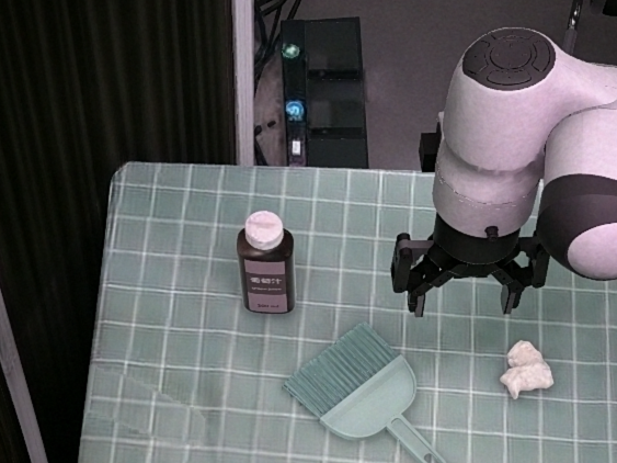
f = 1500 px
[request] Compute the depth of the green hand brush located at (353, 360) in camera coordinates. Round it.
[reply] 1.7 meters
[request] Compute the depth of the dark bottle located at (265, 295) in camera coordinates. Round it.
[reply] 1.7 meters
[request] Compute the depth of the crumpled tissue located at (523, 360) in camera coordinates. Round it.
[reply] 1.7 meters
[request] Compute the depth of the spot at pixel (488, 263) in camera coordinates. Round it.
[reply] 1.3 meters
[request] Compute the depth of the spot at pixel (548, 201) in camera coordinates. Round it.
[reply] 1.1 meters
